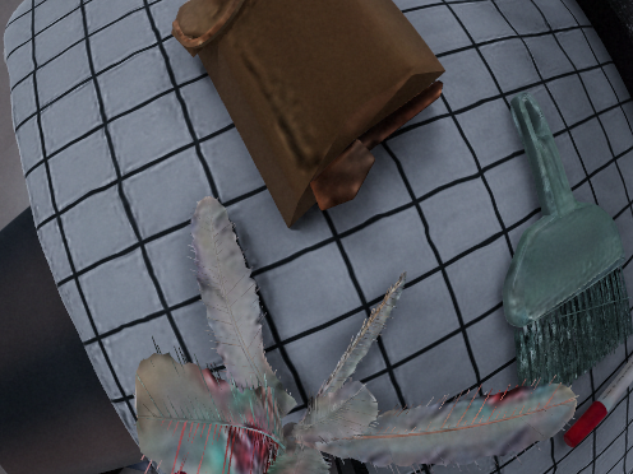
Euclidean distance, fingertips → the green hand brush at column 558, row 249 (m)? Around 0.189 meters
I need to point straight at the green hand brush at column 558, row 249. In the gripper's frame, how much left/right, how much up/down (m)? 0.160 meters right / 0.097 meters up
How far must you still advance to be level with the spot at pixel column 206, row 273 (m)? Around 0.018 meters
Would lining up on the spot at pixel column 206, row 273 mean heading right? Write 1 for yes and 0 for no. 0
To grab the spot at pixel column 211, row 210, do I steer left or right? Left
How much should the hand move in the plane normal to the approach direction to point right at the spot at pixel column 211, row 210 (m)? 0.035 meters left / 0.117 meters up
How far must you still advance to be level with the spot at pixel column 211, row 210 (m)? Around 0.019 meters
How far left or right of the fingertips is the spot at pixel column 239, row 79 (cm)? 2.2 centimeters left
